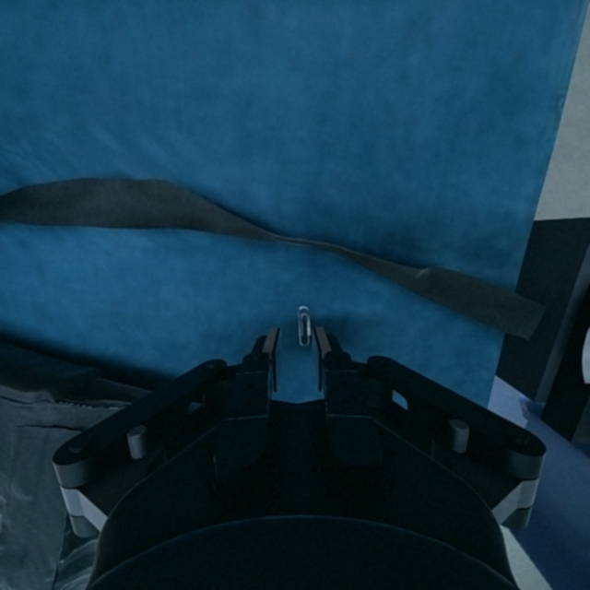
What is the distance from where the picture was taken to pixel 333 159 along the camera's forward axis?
154mm

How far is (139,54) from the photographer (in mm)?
141

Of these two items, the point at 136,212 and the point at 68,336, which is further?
the point at 68,336

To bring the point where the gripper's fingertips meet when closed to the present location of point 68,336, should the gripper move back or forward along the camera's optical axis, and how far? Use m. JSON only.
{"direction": "forward", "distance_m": 0.027}

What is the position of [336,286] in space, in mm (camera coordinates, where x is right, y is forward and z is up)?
(29, 172, 6)

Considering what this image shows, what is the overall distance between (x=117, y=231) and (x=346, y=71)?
0.561ft

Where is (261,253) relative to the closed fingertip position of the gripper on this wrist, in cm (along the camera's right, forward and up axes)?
(-2.4, 1.3, 6.0)

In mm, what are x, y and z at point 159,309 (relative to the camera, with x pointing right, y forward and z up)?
(-96, 176, -10)

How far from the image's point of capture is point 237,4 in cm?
13.5

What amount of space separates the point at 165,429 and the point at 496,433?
0.10 meters

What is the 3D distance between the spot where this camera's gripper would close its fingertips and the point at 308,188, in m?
0.10

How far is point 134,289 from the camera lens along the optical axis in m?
0.17

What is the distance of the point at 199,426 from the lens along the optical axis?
0.10 m

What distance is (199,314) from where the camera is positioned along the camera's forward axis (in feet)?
0.58

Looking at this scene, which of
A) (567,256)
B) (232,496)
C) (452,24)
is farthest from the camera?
(567,256)

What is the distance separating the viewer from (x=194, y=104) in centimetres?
14.7

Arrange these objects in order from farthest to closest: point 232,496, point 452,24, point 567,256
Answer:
point 567,256, point 452,24, point 232,496

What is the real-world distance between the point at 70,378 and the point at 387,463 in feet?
0.62

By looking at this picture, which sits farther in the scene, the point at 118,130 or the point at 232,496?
the point at 118,130

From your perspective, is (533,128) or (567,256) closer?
(533,128)

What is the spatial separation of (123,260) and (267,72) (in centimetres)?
14.7

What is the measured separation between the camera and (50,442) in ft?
0.46

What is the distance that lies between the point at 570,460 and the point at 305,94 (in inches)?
17.83

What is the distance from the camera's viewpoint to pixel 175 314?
0.18 metres

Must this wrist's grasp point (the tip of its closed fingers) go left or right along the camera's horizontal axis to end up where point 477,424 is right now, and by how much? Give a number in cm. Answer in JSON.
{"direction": "right", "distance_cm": 5.2}

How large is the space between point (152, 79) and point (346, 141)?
4.63 inches

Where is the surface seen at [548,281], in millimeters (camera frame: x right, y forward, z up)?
(195, 192, 10)
